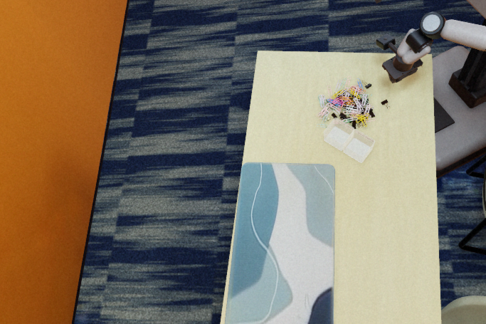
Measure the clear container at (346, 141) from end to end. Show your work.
True size ≈ 15.4 cm
Edge pixels: (327, 127), (369, 152)
Size in the image = √((369 - 327)² + (152 - 127)²) = 49 px
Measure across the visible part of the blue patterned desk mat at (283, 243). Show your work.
True size ≈ 30.1 cm
Edge pixels: (233, 242), (334, 244)
Size in the image = √((334 - 233)² + (244 - 242)²) = 101 px
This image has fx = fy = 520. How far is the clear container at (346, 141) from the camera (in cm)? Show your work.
Distance from the camera = focal length · true size / size in the image = 520 · 15.4 / 49 = 163.4 cm
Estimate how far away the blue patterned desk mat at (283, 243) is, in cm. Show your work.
Distance from the camera = focal length · true size / size in the image = 520 · 30.1 / 101 = 155.0 cm
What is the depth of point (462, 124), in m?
2.207
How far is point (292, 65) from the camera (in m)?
1.828
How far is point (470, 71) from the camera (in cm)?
209.6
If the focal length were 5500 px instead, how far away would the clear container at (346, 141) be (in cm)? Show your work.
Distance from the camera = focal length · true size / size in the image = 5500 · 15.4 / 49 = 1728.6 cm
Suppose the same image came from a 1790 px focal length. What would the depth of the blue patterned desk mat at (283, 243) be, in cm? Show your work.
Distance from the camera = focal length · true size / size in the image = 1790 · 30.1 / 101 = 533.5 cm
